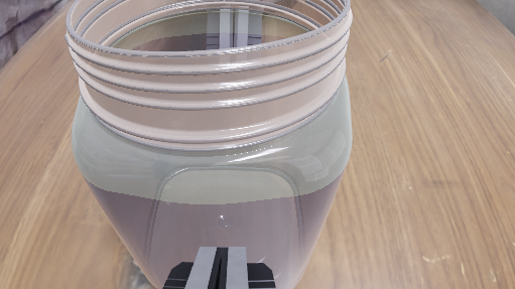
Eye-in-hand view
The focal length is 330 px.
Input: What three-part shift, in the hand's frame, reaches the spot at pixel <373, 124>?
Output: Move the gripper 4.3 inches to the right, 1.7 inches up and 6.4 inches forward.
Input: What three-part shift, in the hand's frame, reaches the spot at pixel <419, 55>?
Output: Move the gripper 7.9 inches to the right, 4.6 inches up and 9.6 inches forward.
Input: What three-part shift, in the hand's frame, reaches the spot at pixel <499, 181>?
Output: Move the gripper 8.0 inches to the right, 0.1 inches up and 4.5 inches forward.
